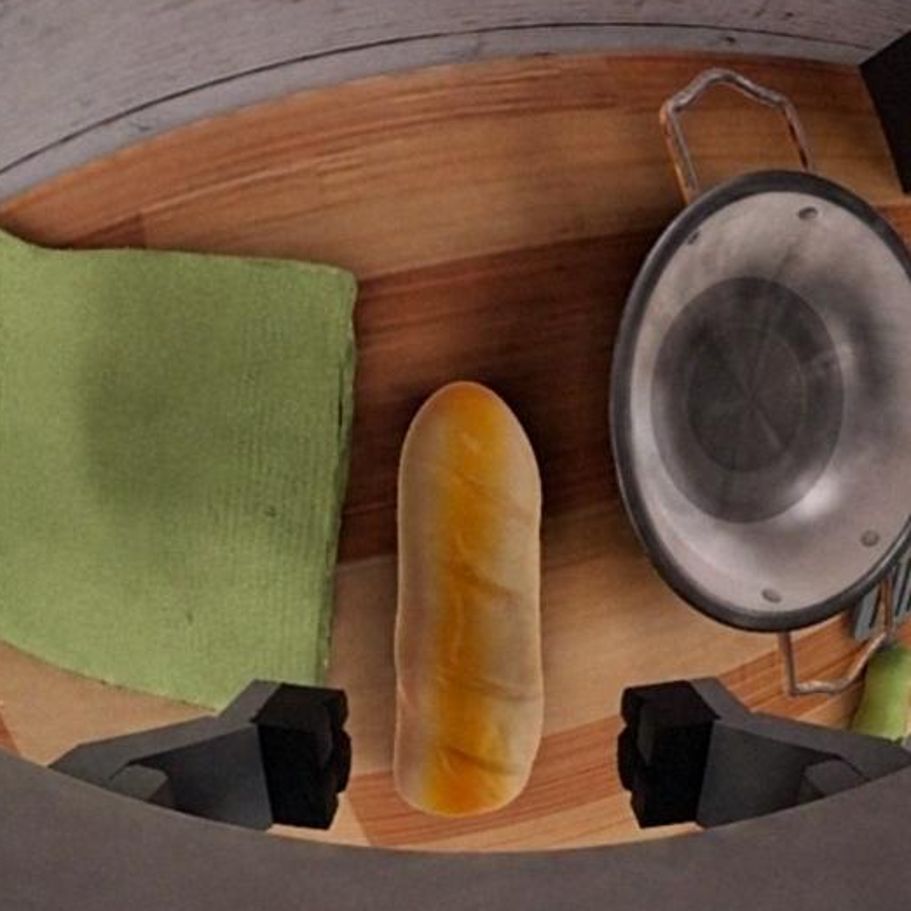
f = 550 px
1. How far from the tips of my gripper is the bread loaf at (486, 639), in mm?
18 mm
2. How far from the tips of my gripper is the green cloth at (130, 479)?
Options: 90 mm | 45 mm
90 mm
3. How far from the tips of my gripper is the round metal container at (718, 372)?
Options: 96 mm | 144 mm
96 mm
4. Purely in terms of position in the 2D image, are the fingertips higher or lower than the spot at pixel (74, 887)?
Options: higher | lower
higher
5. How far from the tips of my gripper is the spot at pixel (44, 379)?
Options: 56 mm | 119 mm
119 mm
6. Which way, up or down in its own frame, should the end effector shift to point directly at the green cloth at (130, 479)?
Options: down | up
up
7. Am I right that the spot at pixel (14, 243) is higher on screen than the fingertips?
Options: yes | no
yes
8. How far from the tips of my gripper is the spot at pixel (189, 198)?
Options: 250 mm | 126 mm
126 mm
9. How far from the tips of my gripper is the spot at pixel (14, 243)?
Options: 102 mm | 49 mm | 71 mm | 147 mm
147 mm
